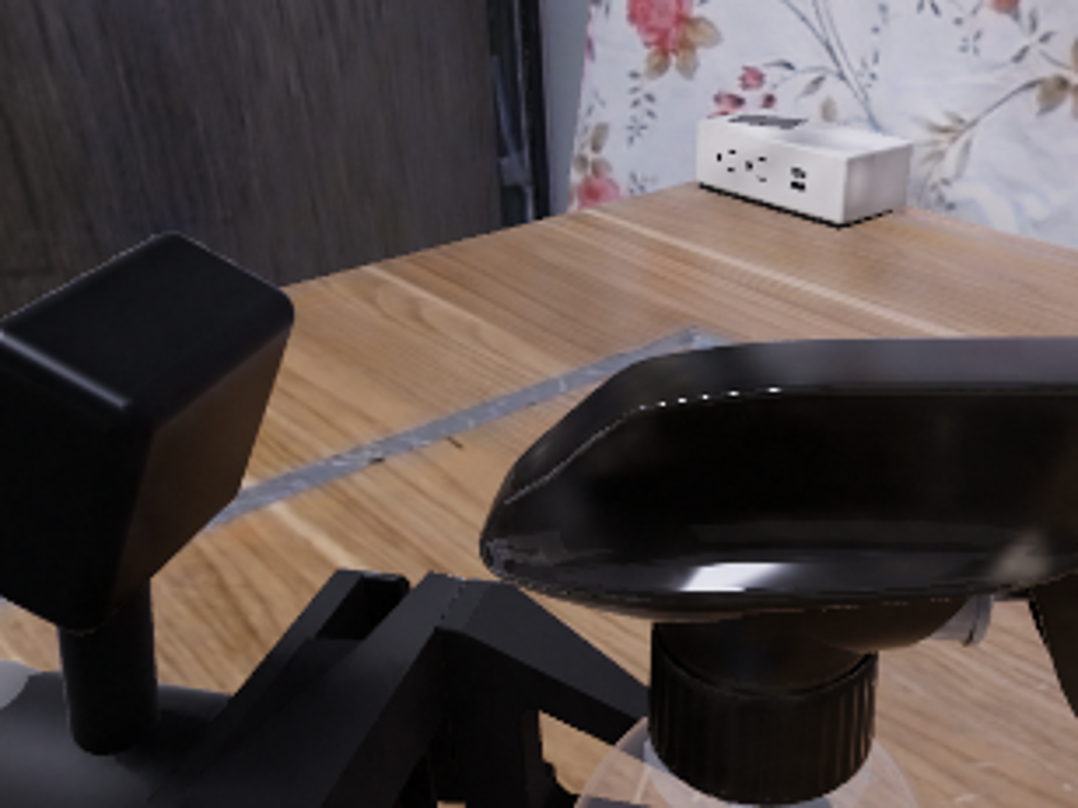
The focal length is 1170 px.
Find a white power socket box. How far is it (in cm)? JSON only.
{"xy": [848, 166], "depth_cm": 75.0}
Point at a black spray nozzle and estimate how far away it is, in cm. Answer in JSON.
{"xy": [778, 638], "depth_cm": 14.1}
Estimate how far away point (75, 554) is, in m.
0.150
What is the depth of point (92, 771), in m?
0.192
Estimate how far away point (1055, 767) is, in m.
0.343
